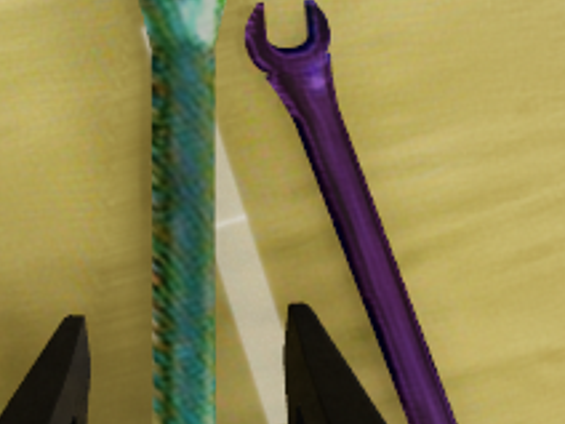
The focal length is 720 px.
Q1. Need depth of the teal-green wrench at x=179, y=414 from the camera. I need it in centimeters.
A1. 15.3

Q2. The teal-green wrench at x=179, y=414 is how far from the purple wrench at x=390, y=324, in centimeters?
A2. 4.7

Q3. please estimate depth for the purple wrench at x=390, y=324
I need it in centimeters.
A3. 15.6

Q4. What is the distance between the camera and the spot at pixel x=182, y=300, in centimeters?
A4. 14.9

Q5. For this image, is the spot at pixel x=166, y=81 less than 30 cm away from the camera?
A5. Yes.

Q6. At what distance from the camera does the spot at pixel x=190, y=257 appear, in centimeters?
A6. 14.7

